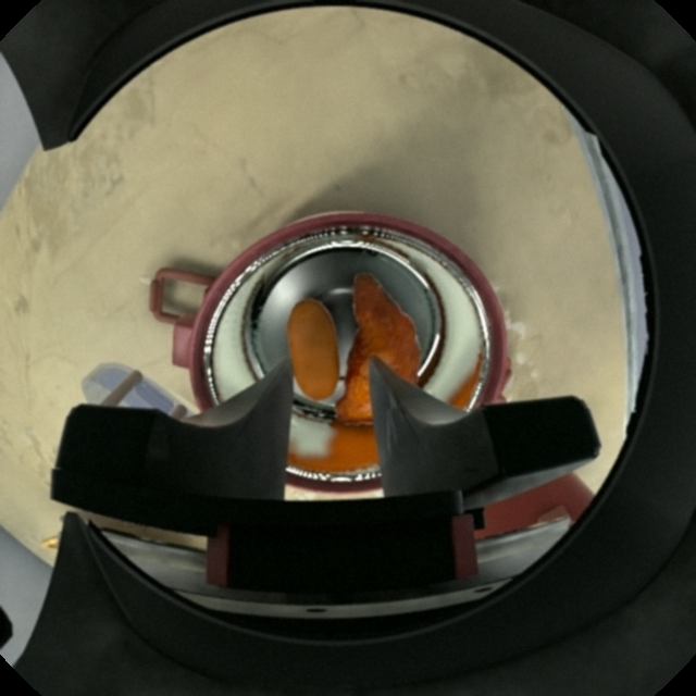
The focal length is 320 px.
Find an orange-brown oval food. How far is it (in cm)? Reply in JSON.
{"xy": [309, 365], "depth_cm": 17.7}
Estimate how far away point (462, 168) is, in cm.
15.2
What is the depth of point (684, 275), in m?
0.010
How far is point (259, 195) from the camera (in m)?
0.152
